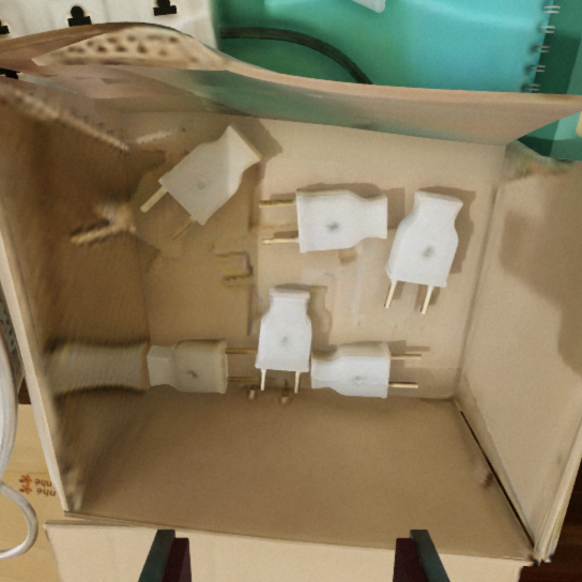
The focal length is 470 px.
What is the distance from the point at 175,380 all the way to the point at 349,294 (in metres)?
0.10

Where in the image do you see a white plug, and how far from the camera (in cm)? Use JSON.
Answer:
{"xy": [287, 353], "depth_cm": 25.2}

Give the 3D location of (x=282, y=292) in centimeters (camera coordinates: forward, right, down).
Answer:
(24.5, -0.4, 0.1)

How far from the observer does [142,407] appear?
25.2cm

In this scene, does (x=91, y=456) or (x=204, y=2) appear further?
(x=91, y=456)

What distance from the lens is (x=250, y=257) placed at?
0.24 metres

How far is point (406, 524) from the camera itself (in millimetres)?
199

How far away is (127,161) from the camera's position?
0.731 feet

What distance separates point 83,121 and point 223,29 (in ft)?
0.23

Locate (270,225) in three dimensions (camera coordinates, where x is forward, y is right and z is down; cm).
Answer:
(23.7, -1.1, -3.3)

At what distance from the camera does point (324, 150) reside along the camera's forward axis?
0.726 ft

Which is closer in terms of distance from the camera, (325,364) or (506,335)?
(506,335)

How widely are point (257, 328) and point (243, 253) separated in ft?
0.15

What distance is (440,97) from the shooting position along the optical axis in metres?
0.12

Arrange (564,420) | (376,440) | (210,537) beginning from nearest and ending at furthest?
(564,420), (210,537), (376,440)

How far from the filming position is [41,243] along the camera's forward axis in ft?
0.53

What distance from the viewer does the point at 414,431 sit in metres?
0.25

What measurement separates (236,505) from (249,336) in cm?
9.0
